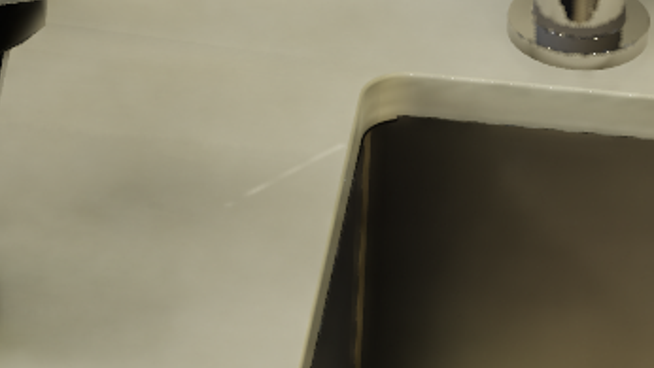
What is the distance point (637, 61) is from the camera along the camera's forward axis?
166.3cm

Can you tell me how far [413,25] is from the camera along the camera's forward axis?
167.9 centimetres

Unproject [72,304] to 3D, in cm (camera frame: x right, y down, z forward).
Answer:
(-8.7, 4.2, 152.3)

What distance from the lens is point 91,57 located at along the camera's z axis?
1653 millimetres

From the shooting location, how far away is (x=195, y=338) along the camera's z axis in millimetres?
1509

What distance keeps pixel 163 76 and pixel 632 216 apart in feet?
0.608

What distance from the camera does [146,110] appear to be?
5.330ft

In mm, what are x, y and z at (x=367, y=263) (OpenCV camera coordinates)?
(16, 30, 1700)

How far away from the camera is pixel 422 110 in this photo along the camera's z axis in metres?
1.659

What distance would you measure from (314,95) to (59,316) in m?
0.167

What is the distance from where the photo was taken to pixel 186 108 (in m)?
1.626

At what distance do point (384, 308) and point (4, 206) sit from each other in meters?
0.200

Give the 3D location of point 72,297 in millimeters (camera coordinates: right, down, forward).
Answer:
(-88, 39, 1526)

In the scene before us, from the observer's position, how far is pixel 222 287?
153.4 cm

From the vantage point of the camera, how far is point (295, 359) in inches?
59.08
